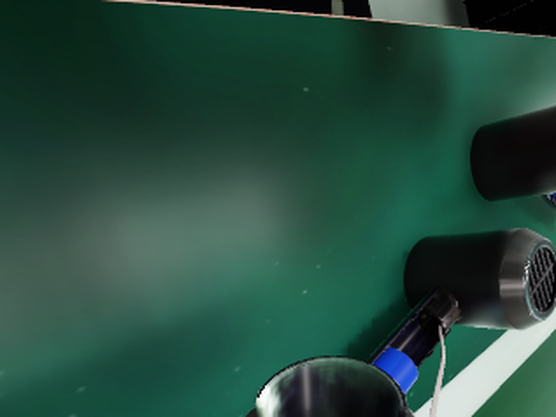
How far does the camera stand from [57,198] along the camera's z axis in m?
0.210

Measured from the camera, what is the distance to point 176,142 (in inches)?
9.55

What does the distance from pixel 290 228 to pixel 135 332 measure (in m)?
0.107

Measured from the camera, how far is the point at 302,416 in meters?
0.107

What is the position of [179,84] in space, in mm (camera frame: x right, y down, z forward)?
(-43, -55, 249)

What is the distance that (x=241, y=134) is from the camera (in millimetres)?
264

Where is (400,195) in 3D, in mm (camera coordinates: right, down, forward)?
(103, -5, 331)

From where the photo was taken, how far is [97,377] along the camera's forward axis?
202 mm

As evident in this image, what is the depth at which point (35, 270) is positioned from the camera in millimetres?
200

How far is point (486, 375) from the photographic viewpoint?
0.369 m

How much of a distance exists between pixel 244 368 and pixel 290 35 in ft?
0.672

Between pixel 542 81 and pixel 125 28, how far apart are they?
467 mm

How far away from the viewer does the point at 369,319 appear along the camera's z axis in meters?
0.295

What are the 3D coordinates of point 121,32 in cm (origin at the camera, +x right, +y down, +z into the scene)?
(-6.5, -7.4, 23.9)

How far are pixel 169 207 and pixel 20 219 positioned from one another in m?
0.061

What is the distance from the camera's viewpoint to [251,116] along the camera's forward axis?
26.9cm

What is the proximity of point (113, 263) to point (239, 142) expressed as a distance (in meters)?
0.096
